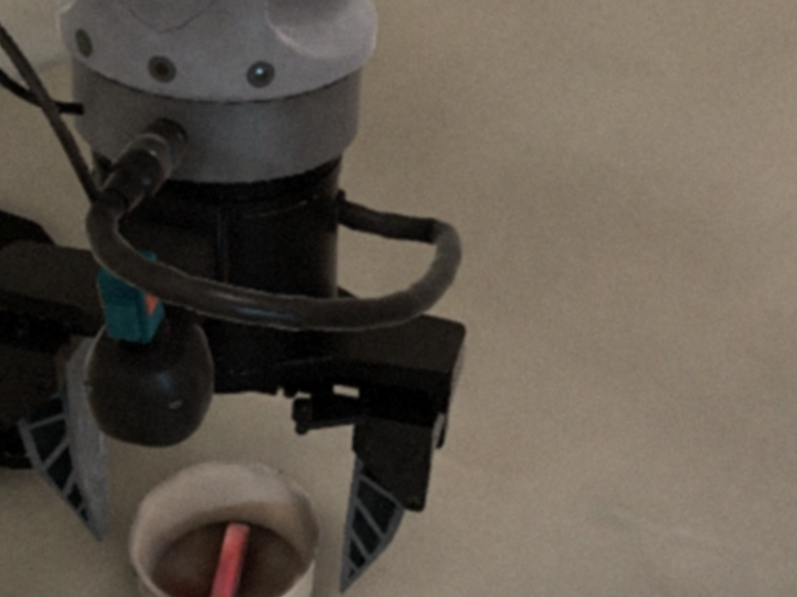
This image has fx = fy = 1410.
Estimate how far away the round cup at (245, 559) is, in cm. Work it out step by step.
True span ≈ 5.9 cm
Opposite edges: (130, 559), (314, 559)
Span in the image = 314 - 130 = 184 px
Distance from the camera = focal length * true span / span in the image = 1410 * 5.9 / 184 = 45.2 cm
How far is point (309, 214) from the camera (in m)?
0.38
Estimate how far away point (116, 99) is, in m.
0.35
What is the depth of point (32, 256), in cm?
42.4
